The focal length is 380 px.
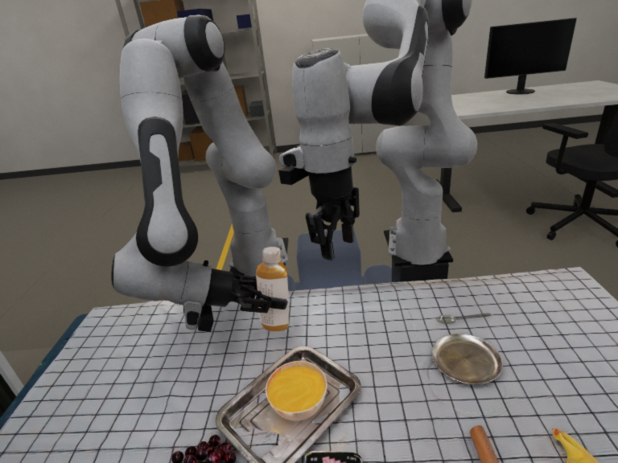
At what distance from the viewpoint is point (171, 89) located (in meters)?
0.715

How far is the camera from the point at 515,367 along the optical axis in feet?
2.583

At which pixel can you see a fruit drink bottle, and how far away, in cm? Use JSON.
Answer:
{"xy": [274, 272], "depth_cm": 79.8}

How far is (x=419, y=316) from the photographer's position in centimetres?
94.5

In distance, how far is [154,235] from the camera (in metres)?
0.634

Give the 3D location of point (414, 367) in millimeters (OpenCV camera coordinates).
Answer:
(221, 287, 809)

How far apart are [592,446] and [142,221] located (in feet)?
2.746

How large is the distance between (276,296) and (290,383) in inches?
6.87

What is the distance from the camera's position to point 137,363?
893 millimetres

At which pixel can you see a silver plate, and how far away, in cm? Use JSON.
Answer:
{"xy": [472, 366], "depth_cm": 79.9}

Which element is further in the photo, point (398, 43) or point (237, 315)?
point (237, 315)

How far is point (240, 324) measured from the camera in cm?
98.0

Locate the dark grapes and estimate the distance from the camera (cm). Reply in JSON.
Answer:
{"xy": [194, 456], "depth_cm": 63.7}

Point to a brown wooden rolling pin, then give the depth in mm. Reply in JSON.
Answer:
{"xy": [477, 433], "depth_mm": 649}

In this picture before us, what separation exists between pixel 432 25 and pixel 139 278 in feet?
2.672

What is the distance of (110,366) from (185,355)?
174 mm

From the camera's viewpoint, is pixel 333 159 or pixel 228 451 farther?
pixel 228 451

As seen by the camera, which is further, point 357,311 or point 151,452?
point 357,311

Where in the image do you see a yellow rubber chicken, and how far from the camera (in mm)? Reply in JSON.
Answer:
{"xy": [570, 448], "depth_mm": 609}

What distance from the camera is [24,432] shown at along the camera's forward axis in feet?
2.496

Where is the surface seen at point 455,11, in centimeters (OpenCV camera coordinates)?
(31.1, -46.6, 81.4)

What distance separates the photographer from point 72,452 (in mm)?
713
